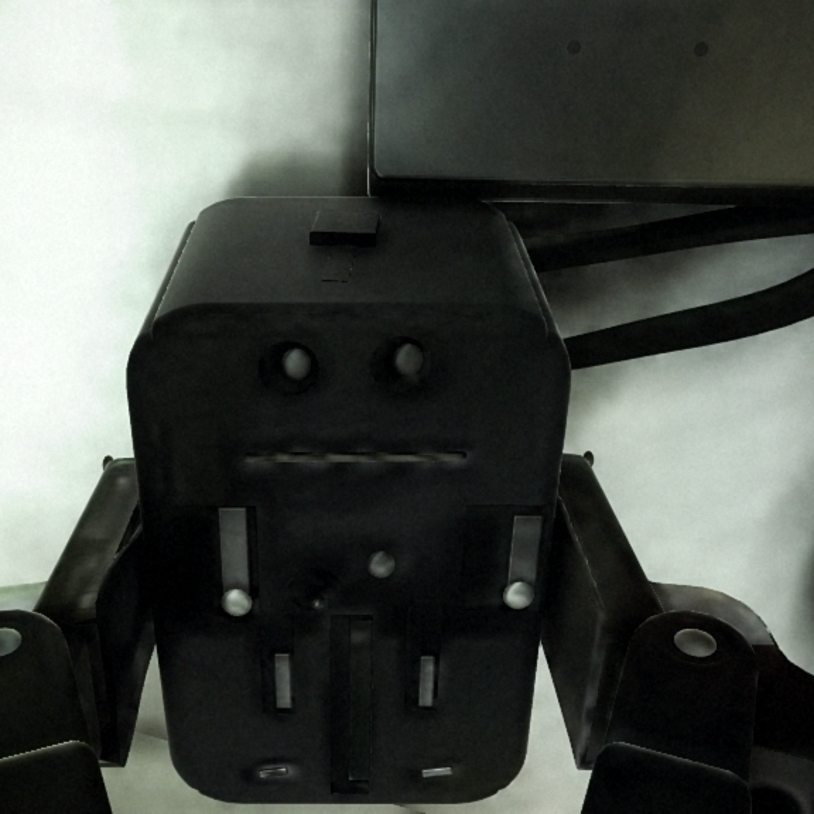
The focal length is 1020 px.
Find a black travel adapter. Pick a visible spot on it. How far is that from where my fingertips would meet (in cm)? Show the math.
Where the fingertips would meet: at (349, 510), depth ≈ 14.9 cm
Black travel adapter: at (368, 561), depth ≈ 12.1 cm
Forward = object depth − fingertip depth = 12.1 − 14.9 = -2.8 cm
Right of the fingertips ≈ 0.2 cm
Down from the fingertips ≈ 0.3 cm
Total distance = √(forward² + right² + down²) = √((-2.8)² + 0.2² + 0.3²) = 2.8 cm
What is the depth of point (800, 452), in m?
0.178
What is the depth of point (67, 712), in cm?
9.1
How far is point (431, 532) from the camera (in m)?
0.119
